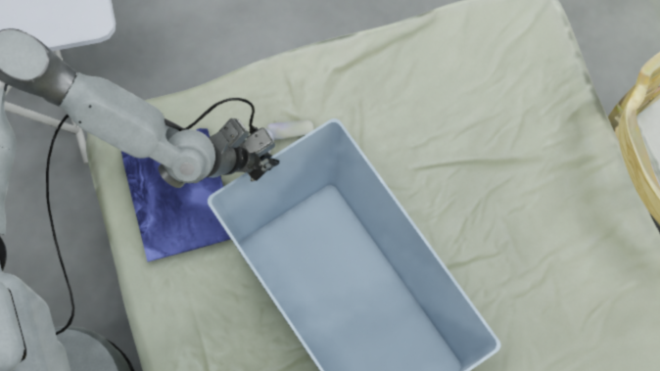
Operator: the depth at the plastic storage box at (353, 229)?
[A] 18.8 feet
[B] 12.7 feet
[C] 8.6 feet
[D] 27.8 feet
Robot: C
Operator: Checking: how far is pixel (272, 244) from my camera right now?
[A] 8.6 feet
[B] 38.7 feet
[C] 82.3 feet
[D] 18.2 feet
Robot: A
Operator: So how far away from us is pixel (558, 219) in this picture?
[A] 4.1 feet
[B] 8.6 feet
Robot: B
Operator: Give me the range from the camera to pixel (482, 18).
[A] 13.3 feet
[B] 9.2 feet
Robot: B
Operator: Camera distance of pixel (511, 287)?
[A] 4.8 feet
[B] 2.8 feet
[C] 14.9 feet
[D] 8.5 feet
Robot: D
